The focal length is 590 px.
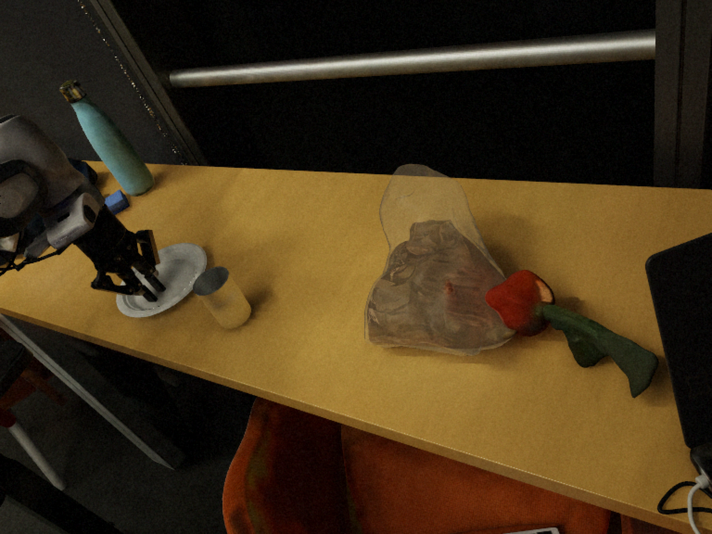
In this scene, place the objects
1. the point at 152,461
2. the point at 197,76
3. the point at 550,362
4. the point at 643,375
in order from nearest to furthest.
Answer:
1. the point at 643,375
2. the point at 550,362
3. the point at 197,76
4. the point at 152,461

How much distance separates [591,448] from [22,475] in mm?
930

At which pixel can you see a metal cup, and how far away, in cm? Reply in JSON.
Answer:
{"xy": [230, 314], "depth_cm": 87.7}

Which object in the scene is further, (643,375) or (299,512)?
(299,512)

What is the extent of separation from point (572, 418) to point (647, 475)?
0.290 ft

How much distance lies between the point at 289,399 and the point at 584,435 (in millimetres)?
362

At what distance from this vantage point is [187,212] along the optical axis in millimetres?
1189

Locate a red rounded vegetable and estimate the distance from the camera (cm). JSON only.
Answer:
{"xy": [527, 317], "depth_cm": 67.5}

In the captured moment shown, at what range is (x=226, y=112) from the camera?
142.2 cm

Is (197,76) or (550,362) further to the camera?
(197,76)

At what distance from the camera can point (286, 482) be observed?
2.898 ft

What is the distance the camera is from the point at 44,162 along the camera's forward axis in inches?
32.72

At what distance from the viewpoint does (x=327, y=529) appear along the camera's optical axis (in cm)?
92.1

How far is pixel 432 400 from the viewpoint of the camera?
699 millimetres

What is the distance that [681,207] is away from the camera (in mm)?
782

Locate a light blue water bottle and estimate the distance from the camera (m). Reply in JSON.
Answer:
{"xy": [122, 150], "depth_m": 1.235}

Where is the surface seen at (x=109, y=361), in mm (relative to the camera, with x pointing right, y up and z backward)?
(-608, -233, -1456)

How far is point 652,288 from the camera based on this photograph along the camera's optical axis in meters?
0.496

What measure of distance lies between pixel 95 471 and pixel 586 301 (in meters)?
1.611

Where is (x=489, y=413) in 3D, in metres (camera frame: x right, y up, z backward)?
(0.151, -0.165, -0.663)
